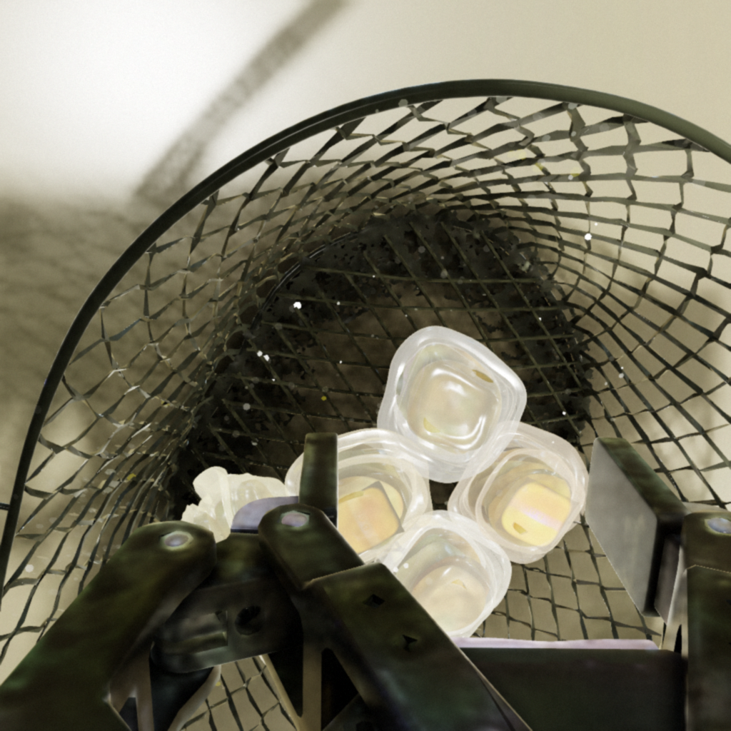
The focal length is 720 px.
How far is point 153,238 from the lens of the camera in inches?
4.69

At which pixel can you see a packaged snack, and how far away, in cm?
[445, 433], 20.6 cm

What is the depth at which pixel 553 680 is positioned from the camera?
91mm

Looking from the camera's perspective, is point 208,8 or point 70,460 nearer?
point 208,8

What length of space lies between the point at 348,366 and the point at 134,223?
0.08 m

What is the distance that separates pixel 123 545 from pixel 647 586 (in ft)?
0.31

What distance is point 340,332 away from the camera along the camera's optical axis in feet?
0.74

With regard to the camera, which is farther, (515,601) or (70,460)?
(515,601)

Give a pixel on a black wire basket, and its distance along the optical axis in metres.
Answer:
(354, 110), 0.115 metres

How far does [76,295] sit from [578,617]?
20.8cm

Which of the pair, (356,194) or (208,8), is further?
(208,8)

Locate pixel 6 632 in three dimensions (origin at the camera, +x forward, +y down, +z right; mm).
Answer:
(242, 89, -120)

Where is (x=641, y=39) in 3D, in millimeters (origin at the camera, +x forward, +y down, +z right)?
(224, -101, 85)

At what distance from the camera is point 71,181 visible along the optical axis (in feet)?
0.70

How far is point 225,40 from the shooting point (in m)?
0.21

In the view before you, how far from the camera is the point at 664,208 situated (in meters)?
0.15

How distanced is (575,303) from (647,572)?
12.2cm

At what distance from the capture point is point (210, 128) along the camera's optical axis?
0.703 feet

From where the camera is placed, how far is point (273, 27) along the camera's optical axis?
210 millimetres
